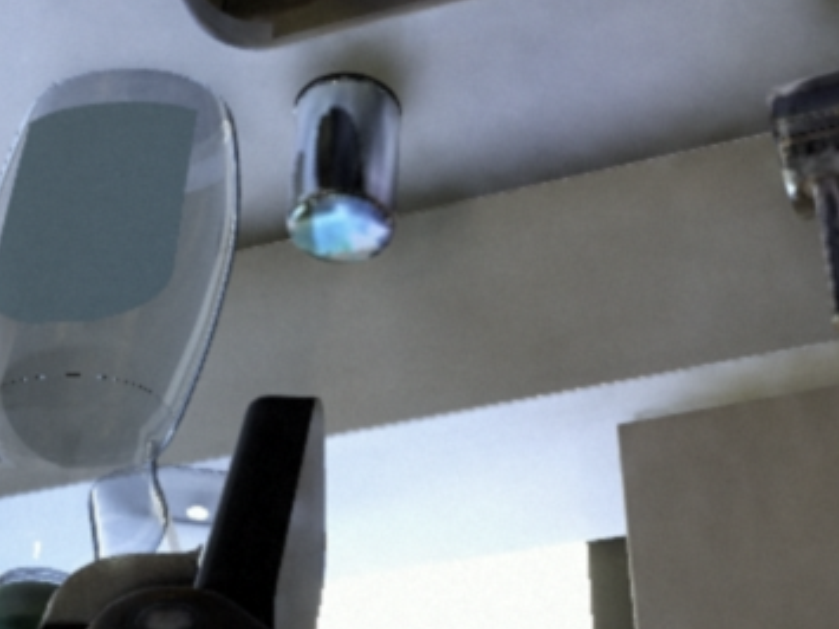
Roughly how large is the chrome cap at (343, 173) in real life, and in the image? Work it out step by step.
True size ≈ 7.1 cm
Edge pixels: (339, 264), (348, 73)
Apparent size = √((348 − 339)² + (264 − 73)²) = 191 px
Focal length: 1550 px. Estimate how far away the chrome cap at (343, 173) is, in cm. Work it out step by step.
Distance from the camera = focal length × true size / apparent size = 1550 × 7.1 / 191 = 57.6 cm
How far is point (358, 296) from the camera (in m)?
0.606
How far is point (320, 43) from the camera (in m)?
0.560
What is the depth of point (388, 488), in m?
0.592
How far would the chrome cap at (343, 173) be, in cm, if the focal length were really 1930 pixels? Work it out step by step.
Distance from the camera = focal length × true size / apparent size = 1930 × 7.1 / 191 = 71.7 cm
